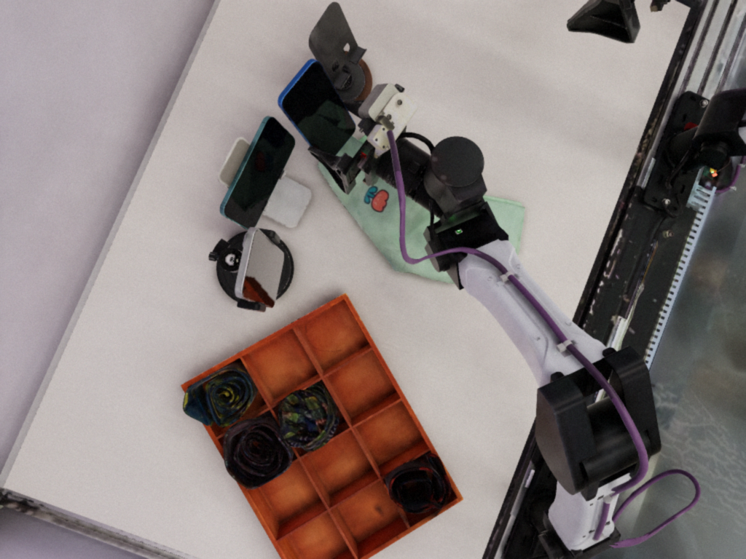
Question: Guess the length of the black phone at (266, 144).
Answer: Roughly 0.147 m at its longest.

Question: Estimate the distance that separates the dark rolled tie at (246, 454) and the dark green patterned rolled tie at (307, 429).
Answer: Somewhere around 0.097 m.

